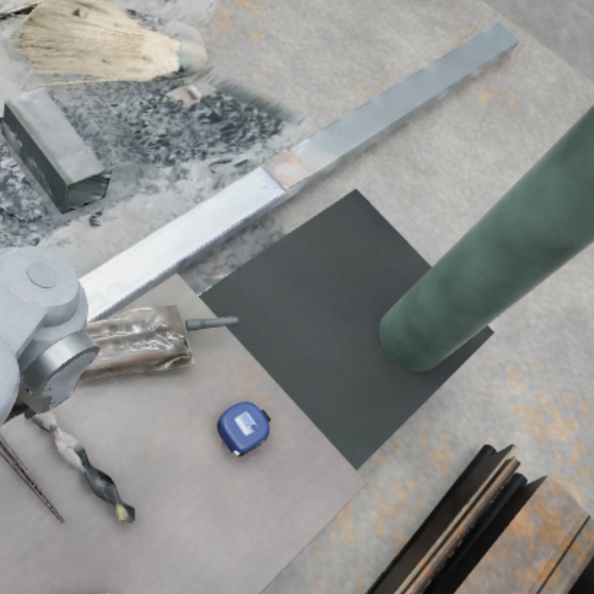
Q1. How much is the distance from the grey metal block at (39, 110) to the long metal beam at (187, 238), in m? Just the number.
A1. 0.33

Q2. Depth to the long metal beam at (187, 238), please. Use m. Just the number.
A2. 1.32

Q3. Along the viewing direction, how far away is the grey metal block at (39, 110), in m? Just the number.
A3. 1.29

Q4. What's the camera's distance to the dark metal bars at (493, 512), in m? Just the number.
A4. 1.29

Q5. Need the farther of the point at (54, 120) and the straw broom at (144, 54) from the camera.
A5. straw broom at (144, 54)

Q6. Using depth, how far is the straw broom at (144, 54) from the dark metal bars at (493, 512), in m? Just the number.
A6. 1.08

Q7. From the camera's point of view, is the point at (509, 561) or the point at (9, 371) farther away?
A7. point at (509, 561)

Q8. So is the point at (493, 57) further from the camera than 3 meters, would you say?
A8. Nope

